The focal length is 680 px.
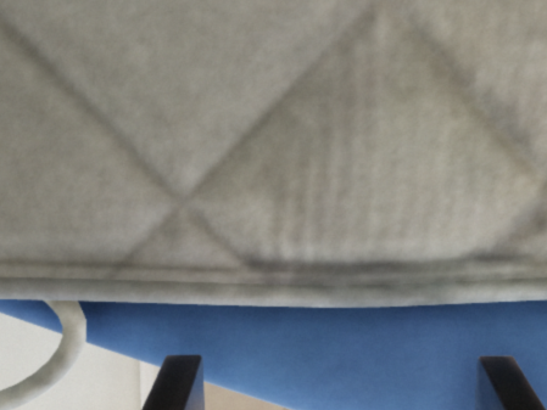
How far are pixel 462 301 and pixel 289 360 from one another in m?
0.04

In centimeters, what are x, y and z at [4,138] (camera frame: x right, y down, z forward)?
(-5.1, -1.3, 13.5)

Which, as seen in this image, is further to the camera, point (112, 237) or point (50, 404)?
point (50, 404)

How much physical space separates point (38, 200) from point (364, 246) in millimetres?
65

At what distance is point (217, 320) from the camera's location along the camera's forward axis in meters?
0.15

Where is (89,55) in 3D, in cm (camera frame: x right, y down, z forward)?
(-3.4, -2.8, 13.1)

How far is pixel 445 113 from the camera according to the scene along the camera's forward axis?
0.13 metres

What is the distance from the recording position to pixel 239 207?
13.6cm

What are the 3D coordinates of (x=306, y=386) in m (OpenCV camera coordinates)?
(0.008, 0.041, 0.156)

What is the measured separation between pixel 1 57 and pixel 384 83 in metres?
0.07

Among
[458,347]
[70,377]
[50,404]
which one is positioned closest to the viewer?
[458,347]

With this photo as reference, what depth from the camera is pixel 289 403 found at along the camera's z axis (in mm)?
161

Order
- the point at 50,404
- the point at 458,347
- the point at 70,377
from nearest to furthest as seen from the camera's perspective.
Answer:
the point at 458,347
the point at 50,404
the point at 70,377

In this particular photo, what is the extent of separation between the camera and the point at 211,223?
0.14 metres

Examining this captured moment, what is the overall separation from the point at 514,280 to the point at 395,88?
0.05 m

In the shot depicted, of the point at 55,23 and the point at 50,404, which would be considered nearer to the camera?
the point at 55,23

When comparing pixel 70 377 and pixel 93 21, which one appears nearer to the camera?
pixel 93 21

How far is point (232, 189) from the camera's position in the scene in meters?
0.14

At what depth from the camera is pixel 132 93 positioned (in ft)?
0.43

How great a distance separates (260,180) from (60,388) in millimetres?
660

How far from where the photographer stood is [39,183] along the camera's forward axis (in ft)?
0.45

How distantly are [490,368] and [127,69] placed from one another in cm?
8.8

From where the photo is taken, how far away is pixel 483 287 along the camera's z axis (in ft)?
0.45
